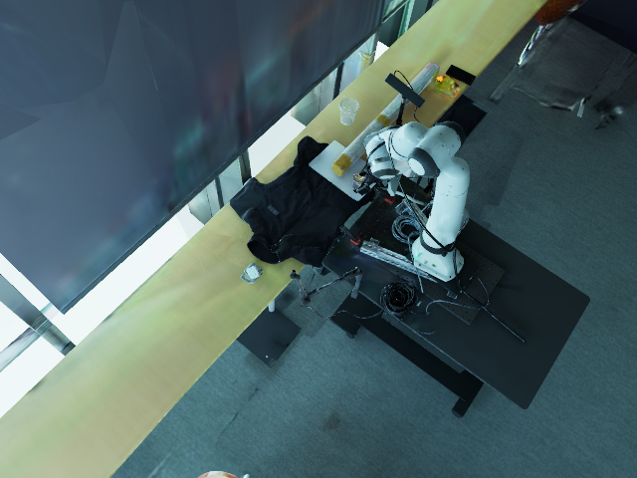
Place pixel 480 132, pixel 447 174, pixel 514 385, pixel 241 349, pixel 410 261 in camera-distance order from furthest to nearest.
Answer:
pixel 480 132 → pixel 241 349 → pixel 410 261 → pixel 514 385 → pixel 447 174

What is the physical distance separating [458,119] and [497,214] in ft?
2.33

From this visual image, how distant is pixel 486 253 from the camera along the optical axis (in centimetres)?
259.7

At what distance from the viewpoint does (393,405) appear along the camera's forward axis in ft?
9.85

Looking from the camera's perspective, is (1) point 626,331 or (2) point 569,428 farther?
(1) point 626,331

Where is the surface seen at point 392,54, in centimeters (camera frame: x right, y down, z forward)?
(39.0, -97.2, 313.5)

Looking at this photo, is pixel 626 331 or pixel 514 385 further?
pixel 626 331

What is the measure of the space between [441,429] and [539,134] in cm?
201.1

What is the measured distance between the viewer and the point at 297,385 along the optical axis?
3.02 metres

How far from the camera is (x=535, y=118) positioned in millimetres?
3897

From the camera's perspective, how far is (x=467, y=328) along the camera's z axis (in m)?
2.44

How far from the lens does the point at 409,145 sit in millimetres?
2009

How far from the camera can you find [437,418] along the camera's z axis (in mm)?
2987

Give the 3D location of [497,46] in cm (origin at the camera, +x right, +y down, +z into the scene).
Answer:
(96.2, -103.8, 320.7)

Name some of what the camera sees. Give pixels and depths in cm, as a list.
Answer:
- black garment [287, 210]: 264.3 cm
- dark phone [465, 75]: 308.7 cm
- coiled grey cable [409, 240]: 255.3 cm
- coiled black cable [388, 287]: 247.0 cm

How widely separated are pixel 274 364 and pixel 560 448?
148.8 cm

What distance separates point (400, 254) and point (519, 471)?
1280 millimetres

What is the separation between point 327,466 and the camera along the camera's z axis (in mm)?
2854
